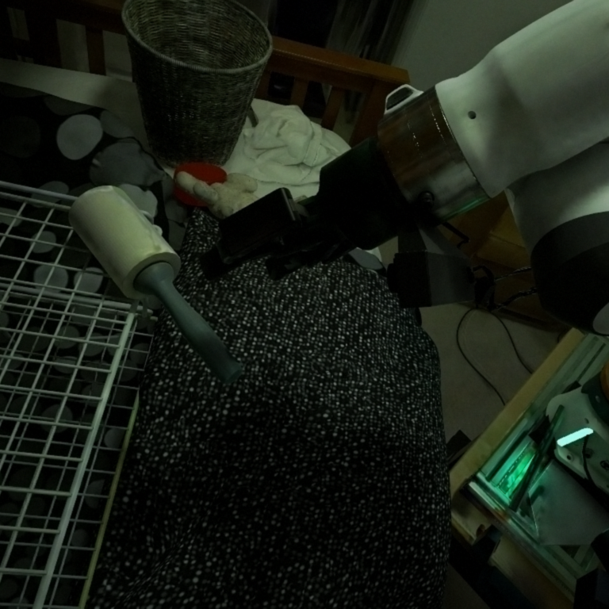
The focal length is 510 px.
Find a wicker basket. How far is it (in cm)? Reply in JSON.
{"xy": [178, 143], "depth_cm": 107.4}
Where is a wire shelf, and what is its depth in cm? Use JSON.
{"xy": [47, 578], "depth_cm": 36.4}
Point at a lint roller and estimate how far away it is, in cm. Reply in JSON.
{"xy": [137, 264], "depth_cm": 47.2}
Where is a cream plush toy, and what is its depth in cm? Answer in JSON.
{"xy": [239, 190], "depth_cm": 104.3}
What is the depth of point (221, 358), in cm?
45.6
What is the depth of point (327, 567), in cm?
57.7
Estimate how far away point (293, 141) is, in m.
1.227
